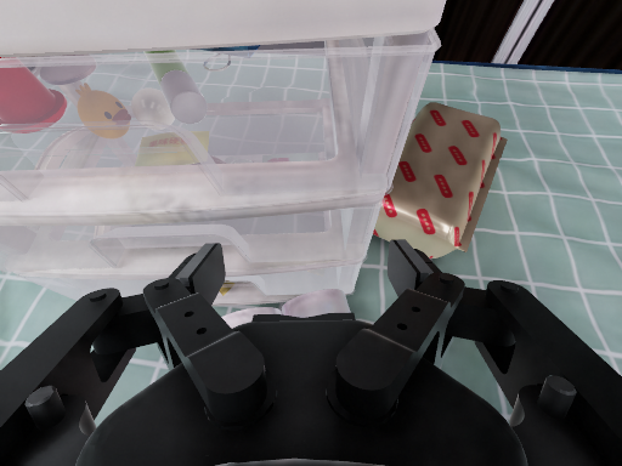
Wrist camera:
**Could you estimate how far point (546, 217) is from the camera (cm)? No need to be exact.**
26 centimetres

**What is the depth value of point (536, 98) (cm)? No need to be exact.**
35 centimetres

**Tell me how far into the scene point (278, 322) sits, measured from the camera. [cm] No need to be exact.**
8 centimetres

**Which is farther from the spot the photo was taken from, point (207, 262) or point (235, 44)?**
Point (207, 262)

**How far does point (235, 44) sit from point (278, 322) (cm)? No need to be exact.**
7 centimetres

